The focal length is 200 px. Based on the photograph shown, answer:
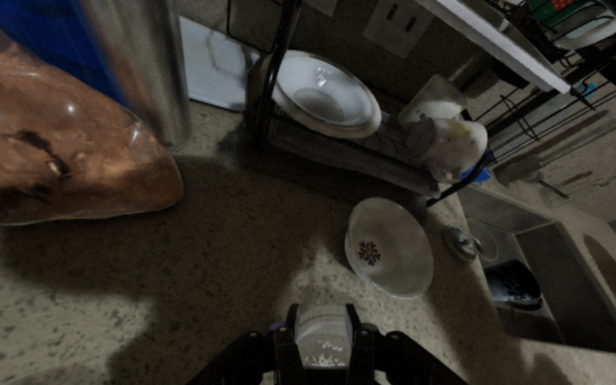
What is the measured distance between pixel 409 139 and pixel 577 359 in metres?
0.561

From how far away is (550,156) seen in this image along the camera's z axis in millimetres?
545

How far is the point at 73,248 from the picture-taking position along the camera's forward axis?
22.5 cm

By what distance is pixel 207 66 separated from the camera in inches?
16.00

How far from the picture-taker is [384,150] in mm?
454

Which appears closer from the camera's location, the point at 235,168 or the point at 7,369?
the point at 7,369

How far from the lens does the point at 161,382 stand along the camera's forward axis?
194 millimetres

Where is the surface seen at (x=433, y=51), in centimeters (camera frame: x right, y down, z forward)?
(28.2, -31.2, 44.4)

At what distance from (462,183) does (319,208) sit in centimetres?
29.0

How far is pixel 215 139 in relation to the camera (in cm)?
35.6

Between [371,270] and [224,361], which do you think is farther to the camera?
[371,270]

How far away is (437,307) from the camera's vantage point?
330mm

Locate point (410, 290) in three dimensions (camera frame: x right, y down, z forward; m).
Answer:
(0.138, 0.133, 0.260)

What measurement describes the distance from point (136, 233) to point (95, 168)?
0.080 m

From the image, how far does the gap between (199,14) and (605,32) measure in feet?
2.125

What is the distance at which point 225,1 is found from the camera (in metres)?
0.438

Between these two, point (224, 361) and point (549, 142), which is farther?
point (549, 142)
